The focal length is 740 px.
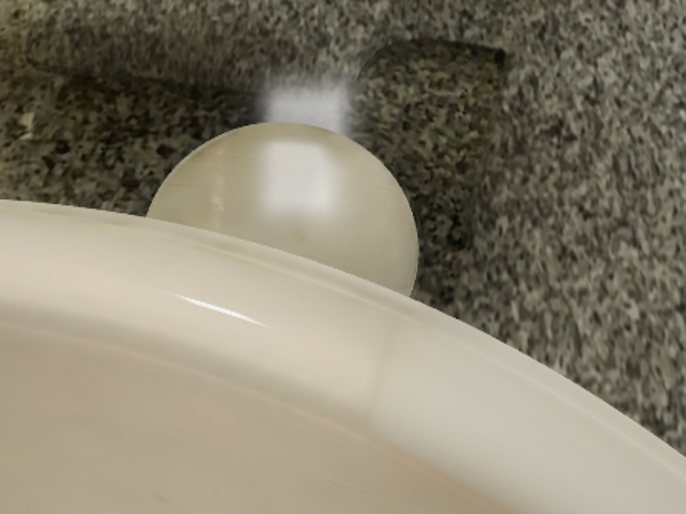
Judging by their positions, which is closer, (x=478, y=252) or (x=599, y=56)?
(x=478, y=252)

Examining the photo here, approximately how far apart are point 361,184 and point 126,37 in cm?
10.7

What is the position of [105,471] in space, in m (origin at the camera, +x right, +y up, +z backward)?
(-0.042, -0.038, -0.128)

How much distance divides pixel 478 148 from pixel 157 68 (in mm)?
116

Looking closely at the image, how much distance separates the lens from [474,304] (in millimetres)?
236

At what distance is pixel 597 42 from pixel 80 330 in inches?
9.31

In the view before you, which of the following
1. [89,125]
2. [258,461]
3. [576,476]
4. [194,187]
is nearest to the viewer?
[576,476]

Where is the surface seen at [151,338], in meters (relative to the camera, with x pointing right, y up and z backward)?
(-0.022, -0.009, -0.085)

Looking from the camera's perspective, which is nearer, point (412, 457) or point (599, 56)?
point (412, 457)

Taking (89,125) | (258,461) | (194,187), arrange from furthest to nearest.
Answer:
(89,125) > (194,187) > (258,461)

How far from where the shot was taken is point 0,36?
0.867 ft

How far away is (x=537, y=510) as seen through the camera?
0.081 meters

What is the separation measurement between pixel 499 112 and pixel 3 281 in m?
0.205

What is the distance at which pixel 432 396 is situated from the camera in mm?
83

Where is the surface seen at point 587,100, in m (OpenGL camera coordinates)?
(0.085, 0.055, -0.262)

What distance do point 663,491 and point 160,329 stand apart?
0.059 meters

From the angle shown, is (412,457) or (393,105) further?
(393,105)

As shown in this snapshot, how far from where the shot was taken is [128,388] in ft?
0.332

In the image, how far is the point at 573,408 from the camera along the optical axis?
9.0cm

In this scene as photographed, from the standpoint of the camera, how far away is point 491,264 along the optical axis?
24.0 cm

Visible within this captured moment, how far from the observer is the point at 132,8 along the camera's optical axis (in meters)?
0.270

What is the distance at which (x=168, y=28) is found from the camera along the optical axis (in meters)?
0.267
